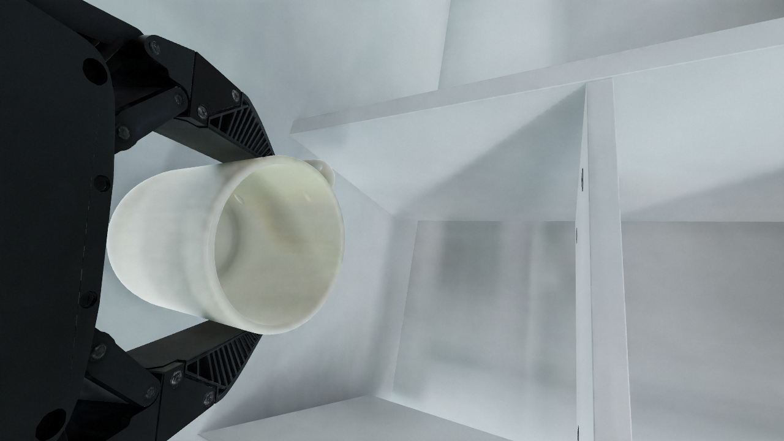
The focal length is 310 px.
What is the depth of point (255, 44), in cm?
27.0
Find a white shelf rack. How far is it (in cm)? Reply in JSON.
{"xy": [549, 165], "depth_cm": 27.7}
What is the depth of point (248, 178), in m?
0.181
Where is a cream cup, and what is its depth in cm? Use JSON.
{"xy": [218, 249], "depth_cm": 21.0}
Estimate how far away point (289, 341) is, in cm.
30.4
